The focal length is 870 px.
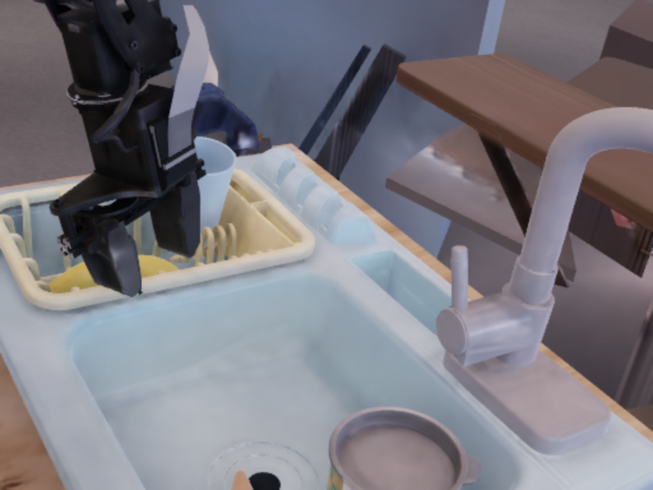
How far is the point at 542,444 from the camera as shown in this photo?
42.7cm

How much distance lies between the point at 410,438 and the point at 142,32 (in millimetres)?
237

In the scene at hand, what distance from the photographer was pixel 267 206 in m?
0.609

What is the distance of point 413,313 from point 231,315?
124mm

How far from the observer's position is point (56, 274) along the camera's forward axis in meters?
0.593

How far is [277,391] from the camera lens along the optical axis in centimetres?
53.3

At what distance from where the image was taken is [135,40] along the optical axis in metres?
0.410

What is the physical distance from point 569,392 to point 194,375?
221 mm

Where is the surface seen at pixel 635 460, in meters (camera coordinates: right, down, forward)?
(0.154, 0.107, 0.435)

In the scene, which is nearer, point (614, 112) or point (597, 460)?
point (614, 112)

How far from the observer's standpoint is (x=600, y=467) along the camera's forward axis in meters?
0.427

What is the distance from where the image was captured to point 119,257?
448 mm

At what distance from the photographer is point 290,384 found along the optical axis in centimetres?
54.0

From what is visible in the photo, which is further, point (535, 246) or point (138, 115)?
point (535, 246)

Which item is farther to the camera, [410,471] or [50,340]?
[50,340]

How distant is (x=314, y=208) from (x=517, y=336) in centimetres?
19.3

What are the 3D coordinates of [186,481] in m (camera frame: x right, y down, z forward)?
(-0.074, 0.125, 0.462)
